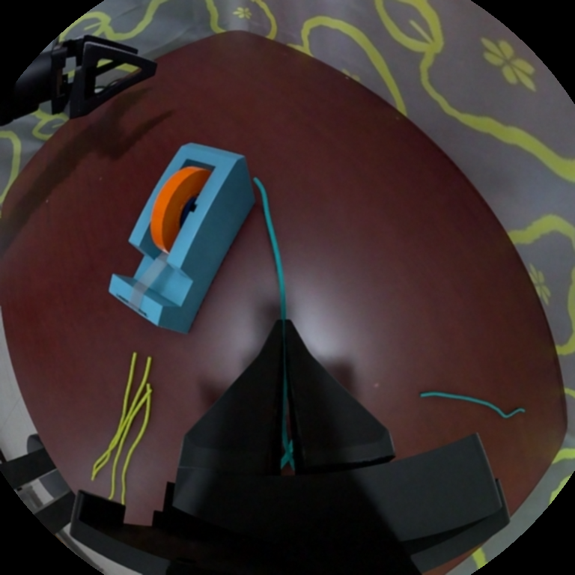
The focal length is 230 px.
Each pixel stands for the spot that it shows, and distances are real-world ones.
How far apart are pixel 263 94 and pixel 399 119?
0.523 feet

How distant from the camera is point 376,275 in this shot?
0.167 metres

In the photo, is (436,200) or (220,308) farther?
(436,200)

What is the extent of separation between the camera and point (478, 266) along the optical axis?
0.560 feet

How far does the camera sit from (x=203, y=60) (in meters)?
0.229

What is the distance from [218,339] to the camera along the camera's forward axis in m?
0.158

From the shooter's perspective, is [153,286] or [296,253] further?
[296,253]

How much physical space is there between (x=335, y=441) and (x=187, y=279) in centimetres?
12.2

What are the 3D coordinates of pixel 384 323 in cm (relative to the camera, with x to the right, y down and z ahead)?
(7.1, 2.6, 16.1)

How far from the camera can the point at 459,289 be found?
0.546 feet

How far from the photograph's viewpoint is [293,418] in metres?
0.087

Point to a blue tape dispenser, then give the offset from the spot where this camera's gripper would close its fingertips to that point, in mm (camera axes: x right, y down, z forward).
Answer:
(162, 284), offset (-76, -22, 18)

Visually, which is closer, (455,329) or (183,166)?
(183,166)

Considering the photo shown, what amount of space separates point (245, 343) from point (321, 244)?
90mm

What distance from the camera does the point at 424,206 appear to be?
0.590ft

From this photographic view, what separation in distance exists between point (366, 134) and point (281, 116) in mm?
88

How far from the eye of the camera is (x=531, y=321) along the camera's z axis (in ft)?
0.529

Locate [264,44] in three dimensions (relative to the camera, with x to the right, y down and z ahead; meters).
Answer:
(-0.038, -0.403, 0.238)
